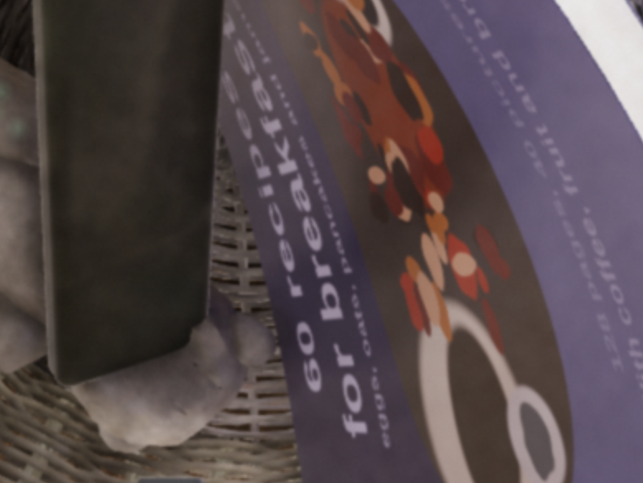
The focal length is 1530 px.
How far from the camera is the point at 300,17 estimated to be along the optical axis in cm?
34.8

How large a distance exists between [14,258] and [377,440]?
10.6 cm

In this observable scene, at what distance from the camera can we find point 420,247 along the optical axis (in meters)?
0.345

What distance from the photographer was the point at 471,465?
35.0cm

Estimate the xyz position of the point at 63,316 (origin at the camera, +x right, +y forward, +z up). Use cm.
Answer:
(-6.5, 39.2, -1.9)

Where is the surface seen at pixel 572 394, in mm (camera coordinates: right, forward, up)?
(49, 296, -30)

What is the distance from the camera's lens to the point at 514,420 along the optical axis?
0.325 metres

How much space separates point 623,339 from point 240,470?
0.221 metres

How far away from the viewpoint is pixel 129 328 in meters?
0.406

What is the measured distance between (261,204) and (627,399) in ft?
0.582

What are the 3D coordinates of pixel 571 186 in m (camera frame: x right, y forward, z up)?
(0.043, 0.261, 0.010)

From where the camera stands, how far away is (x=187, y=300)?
41.0 cm

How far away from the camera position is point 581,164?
0.253 metres

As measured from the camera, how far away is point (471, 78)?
277 mm

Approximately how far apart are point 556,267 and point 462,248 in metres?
0.043

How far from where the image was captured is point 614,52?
226 mm
